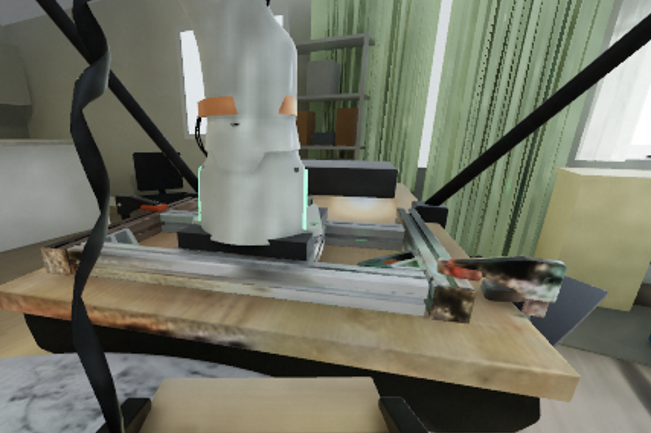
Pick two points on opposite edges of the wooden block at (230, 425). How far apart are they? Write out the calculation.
Real size ≈ 7.1 cm
Endpoints: (142, 426), (385, 424)
Apparent size = √((385 - 142)² + (426 - 424)²) = 243 px
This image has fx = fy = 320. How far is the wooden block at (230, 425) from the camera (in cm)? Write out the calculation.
Depth = focal length · real size / apparent size = 320 · 7.1 / 243 = 9.3 cm
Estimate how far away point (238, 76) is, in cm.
33.5
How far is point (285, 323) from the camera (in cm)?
32.9
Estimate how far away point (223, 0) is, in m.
0.306
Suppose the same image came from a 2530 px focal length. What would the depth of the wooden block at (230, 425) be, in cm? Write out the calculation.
Depth = focal length · real size / apparent size = 2530 · 7.1 / 243 = 73.9 cm
